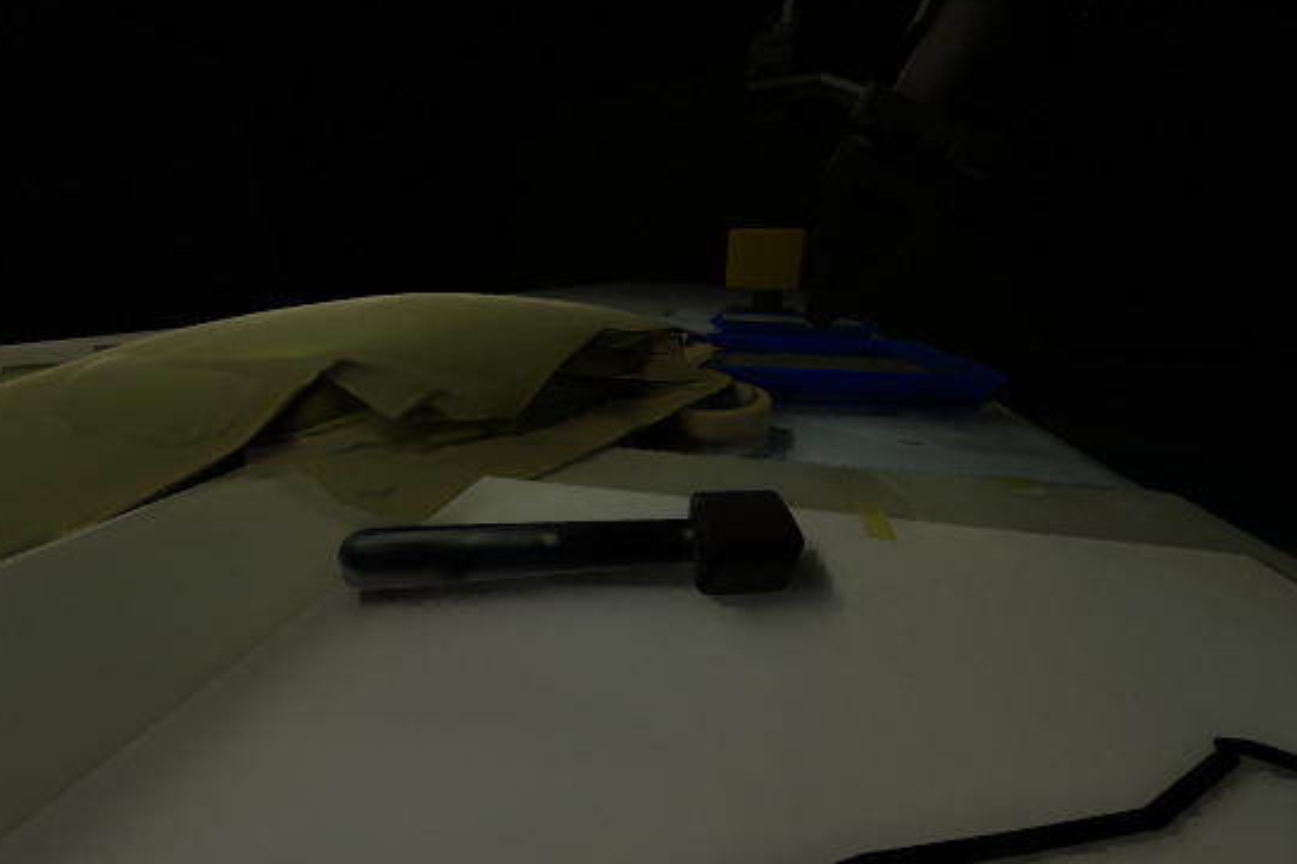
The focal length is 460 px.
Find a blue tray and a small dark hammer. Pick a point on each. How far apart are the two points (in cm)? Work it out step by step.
Blue tray: pixel (960, 370), depth ≈ 43.4 cm
Small dark hammer: pixel (748, 543), depth ≈ 11.5 cm
Difference across the image ≈ 27.9 cm
Depth difference = 43.4 − 11.5 = 31.9 cm
Distance = √(difference across the image² + depth difference²) = √(27.9² + 31.9²) = 42.4 cm
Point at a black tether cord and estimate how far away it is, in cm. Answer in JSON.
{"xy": [1122, 824], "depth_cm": 7.2}
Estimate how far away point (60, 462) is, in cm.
20.2
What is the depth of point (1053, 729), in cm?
9.0
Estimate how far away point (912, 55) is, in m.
0.215
